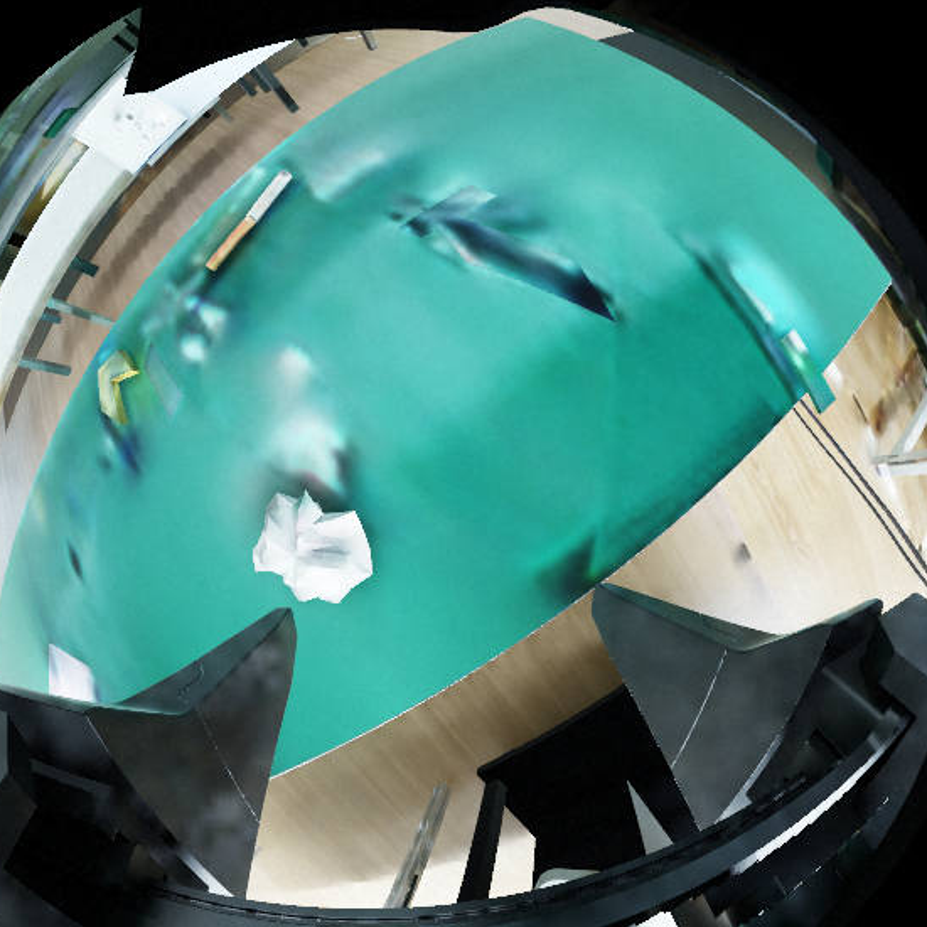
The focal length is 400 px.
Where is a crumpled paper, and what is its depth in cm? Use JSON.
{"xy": [332, 553], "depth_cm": 25.1}
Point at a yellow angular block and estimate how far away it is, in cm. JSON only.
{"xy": [110, 386], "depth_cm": 34.8}
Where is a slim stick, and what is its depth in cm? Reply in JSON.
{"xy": [267, 196], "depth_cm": 28.6}
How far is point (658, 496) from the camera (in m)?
0.231
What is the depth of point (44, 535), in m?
0.425
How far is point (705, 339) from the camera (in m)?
0.214
